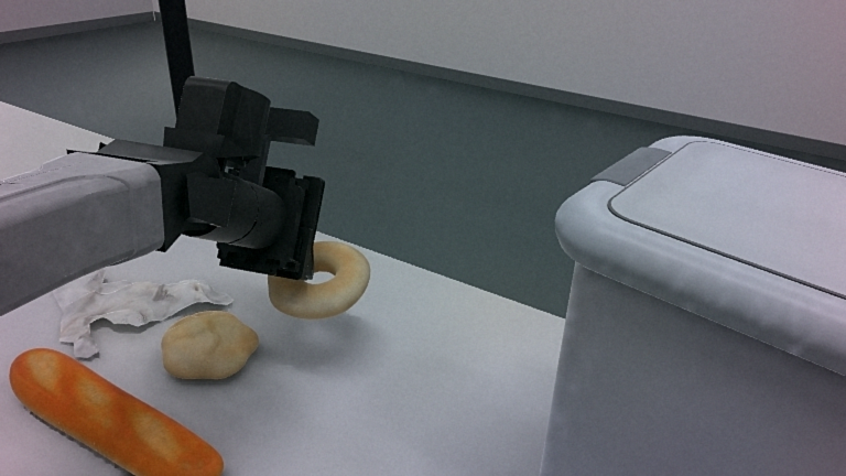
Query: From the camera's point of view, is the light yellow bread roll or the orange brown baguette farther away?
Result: The light yellow bread roll
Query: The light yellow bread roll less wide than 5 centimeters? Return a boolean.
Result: False
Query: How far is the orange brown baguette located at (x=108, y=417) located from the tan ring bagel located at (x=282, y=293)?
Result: 19.1 centimeters
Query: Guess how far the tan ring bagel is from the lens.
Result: 59.7 centimeters
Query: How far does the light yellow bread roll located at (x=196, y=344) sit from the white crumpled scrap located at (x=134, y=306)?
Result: 13.9 centimeters
